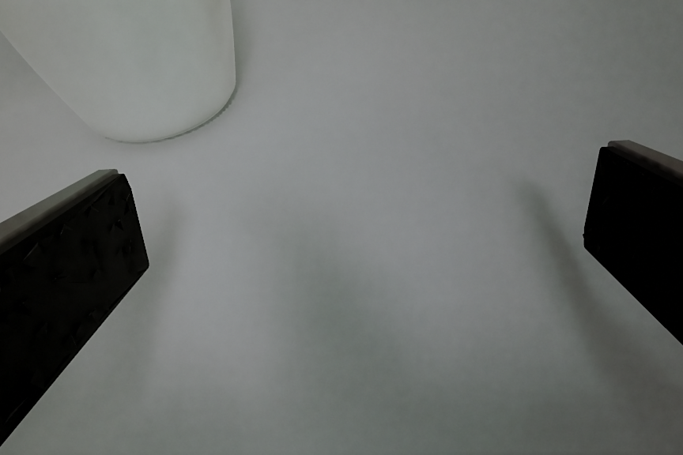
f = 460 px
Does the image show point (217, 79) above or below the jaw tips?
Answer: In the image, point (217, 79) is above the jaw tips.
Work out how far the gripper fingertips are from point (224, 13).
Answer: The fingertips are 9.4 cm from point (224, 13).
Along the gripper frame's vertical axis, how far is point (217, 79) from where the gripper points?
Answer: Move the gripper 1.8 cm up.
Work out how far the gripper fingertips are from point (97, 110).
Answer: The fingertips are 10.2 cm from point (97, 110).
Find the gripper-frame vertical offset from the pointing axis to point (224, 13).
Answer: It's 3.9 cm up in the gripper's frame.
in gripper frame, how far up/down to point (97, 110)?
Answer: The gripper should go 1.0 cm up.
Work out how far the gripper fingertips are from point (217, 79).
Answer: The fingertips are 9.0 cm from point (217, 79).
